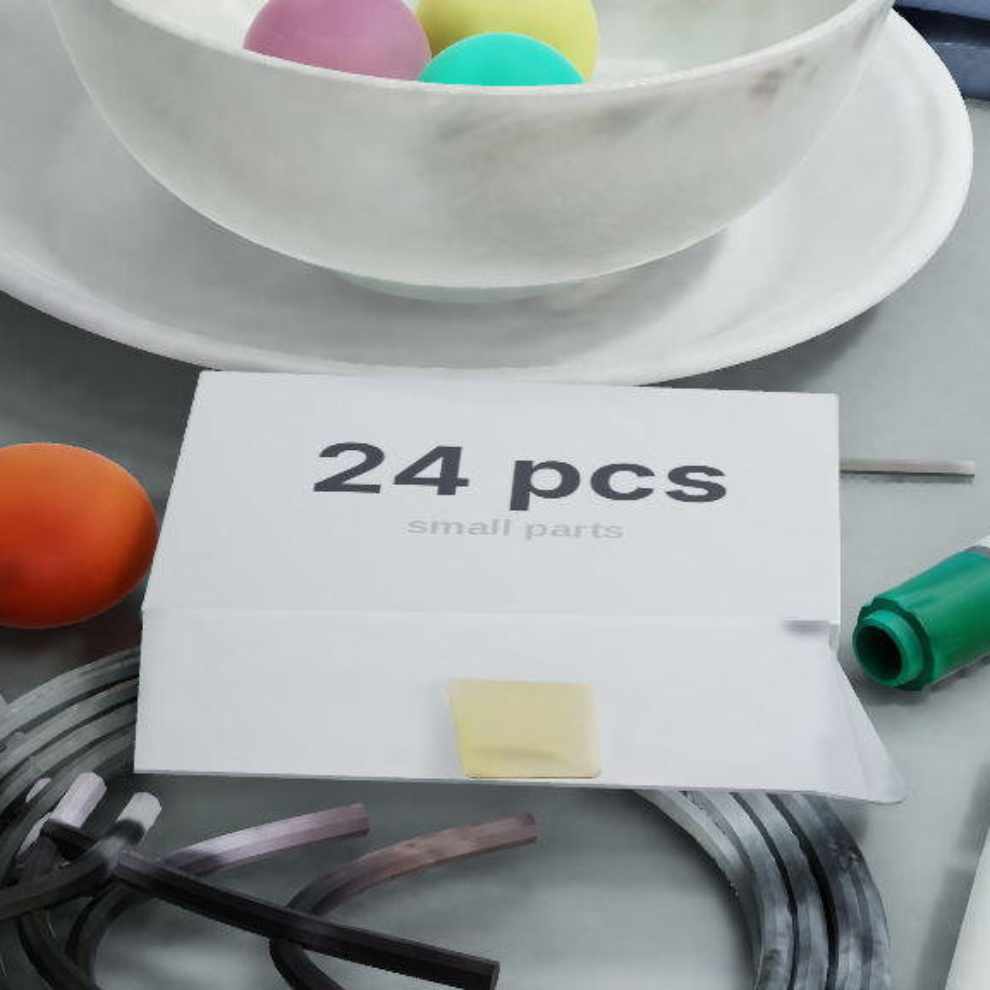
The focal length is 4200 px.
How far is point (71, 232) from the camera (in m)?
0.855
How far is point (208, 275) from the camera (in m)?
0.845
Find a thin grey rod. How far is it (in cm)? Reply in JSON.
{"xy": [953, 468], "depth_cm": 80.4}
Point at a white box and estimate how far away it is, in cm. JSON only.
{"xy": [299, 516], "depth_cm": 72.0}
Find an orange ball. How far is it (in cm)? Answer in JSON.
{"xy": [43, 521], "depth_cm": 72.7}
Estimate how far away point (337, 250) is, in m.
0.795
